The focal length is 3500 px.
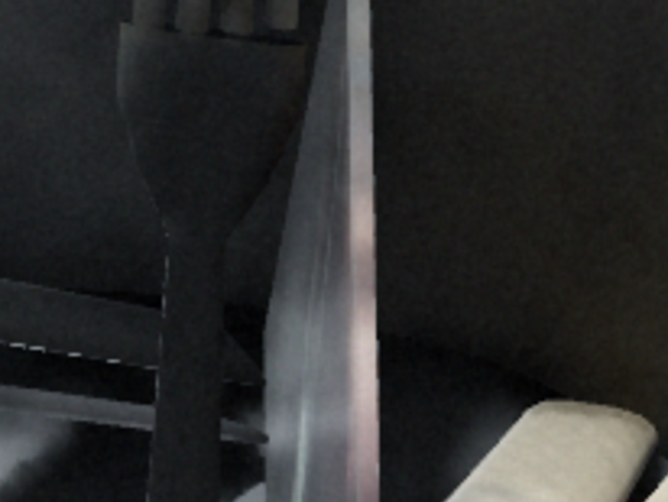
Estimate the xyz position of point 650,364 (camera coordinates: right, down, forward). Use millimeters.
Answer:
(39, 14, 429)

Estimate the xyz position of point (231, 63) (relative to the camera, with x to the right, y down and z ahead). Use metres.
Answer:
(-0.010, -0.019, 0.354)

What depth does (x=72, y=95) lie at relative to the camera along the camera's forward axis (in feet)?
1.33

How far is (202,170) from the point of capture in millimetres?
360

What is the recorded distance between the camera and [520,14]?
382 millimetres

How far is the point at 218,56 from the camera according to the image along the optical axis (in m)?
0.35

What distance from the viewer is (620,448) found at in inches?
16.11

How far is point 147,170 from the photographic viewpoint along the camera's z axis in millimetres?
361

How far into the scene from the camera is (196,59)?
0.35 meters

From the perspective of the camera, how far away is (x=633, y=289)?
1.374 feet

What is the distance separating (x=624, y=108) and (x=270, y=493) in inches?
2.75

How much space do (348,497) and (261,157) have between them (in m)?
0.04

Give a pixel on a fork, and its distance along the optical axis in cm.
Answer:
(209, 179), 36.0 cm
